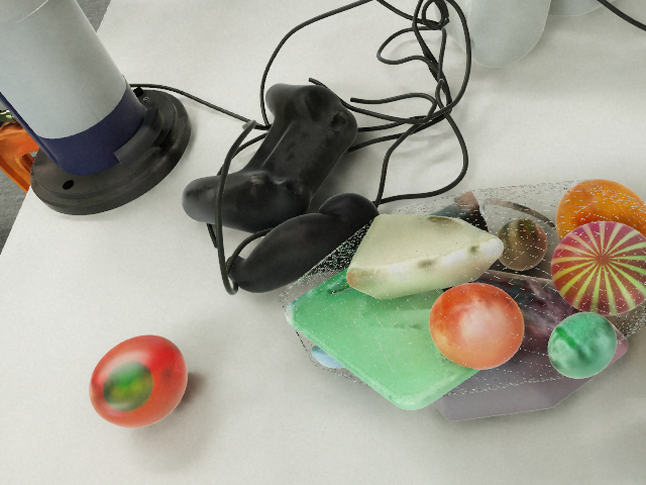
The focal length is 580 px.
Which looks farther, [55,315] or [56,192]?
[56,192]

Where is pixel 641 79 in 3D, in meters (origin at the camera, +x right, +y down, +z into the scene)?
(0.255, -0.130, 0.464)

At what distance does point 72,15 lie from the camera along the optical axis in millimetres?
448

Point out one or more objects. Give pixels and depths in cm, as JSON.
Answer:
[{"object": "toy green ball", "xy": [588, 346], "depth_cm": 27.8}, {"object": "red tomato toy", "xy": [133, 386], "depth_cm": 35.2}]

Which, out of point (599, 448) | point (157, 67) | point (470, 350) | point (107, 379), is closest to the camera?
point (470, 350)

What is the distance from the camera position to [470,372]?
290mm

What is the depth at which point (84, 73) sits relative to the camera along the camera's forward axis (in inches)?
18.36

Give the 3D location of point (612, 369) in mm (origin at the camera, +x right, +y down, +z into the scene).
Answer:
(168, 74, 337)

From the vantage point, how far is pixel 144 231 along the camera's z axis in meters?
0.494

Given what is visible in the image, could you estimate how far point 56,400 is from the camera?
41.5cm

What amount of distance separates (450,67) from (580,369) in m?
0.331

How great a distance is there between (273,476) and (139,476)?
8.8 centimetres

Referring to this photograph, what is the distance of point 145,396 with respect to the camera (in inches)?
13.82

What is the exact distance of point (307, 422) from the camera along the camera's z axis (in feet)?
1.186

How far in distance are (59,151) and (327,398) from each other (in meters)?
0.326

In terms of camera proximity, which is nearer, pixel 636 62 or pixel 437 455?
pixel 437 455

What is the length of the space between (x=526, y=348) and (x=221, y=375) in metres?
0.201

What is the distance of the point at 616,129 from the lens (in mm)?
440
